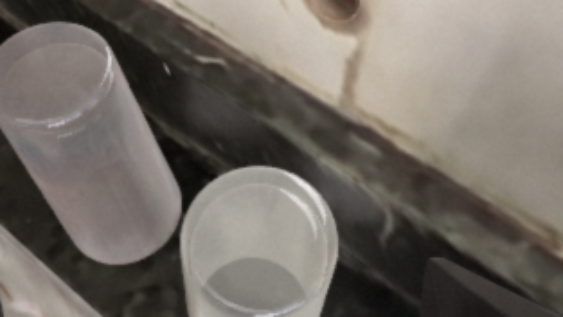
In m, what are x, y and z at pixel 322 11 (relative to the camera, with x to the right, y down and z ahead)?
(0.015, -0.055, 0.201)

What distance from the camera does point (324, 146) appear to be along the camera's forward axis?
23.5 cm

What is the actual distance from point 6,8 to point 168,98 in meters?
0.149

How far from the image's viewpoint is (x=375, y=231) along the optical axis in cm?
25.4

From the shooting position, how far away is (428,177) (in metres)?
0.230

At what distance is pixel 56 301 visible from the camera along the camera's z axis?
0.421m

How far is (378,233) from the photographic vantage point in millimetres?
253

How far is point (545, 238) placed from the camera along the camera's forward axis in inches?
8.70

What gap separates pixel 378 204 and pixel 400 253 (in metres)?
0.034

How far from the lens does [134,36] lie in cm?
25.9

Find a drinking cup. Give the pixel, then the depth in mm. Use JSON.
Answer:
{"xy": [125, 191], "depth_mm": 236}

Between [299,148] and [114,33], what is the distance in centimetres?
11.3

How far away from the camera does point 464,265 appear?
0.741ft

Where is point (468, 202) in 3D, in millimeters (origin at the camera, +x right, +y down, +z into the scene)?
(74, 16, 226)
